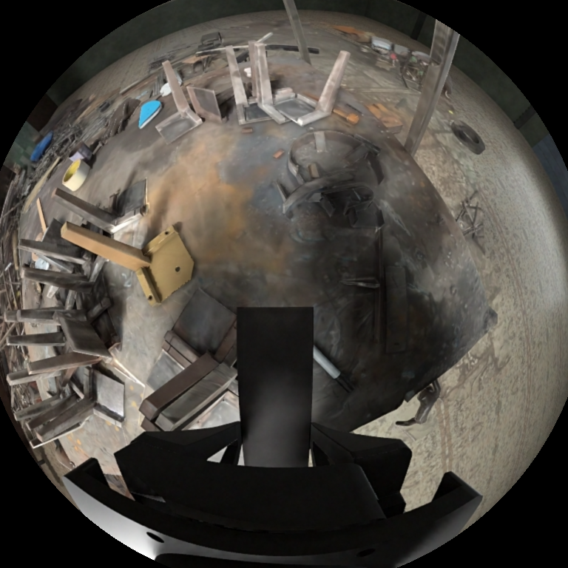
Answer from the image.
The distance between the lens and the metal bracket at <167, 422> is 5 inches.
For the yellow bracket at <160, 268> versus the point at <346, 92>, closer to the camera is the yellow bracket at <160, 268>.
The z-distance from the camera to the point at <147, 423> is 5 inches.
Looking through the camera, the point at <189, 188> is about 15 inches away.
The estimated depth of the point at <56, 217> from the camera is 15 inches.
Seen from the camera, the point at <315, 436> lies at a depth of 4 inches.
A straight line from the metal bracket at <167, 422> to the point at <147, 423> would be 1 inch long.
